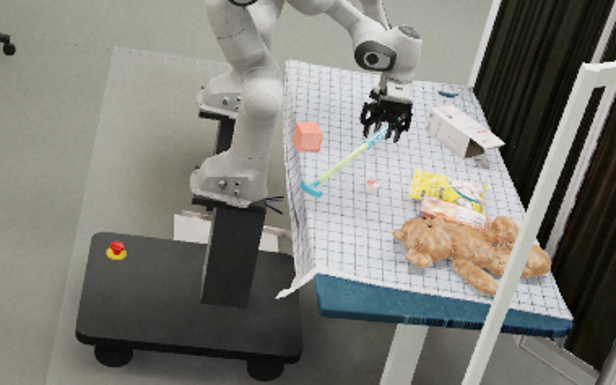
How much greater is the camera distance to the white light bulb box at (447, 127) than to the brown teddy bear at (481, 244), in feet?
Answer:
It's 1.9 ft farther away.
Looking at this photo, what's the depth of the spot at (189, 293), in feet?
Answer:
12.2 ft, roughly.
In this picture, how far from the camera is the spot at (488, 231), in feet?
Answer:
I'd say 10.6 ft.
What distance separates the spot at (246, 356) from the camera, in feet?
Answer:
It's 11.6 ft away.
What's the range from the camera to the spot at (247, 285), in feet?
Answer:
Close to 10.9 ft.
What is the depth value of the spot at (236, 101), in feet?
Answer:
Maybe 11.7 ft.
